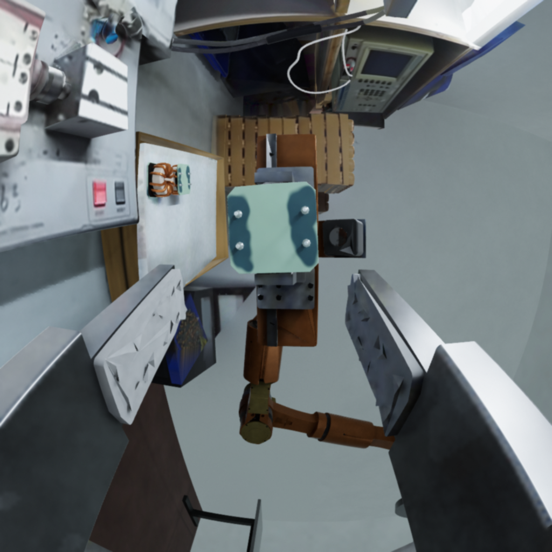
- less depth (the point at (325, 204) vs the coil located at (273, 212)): The coil located at (273, 212).
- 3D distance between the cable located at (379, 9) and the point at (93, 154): 0.360m.
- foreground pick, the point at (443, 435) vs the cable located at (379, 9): The point at (443, 435).
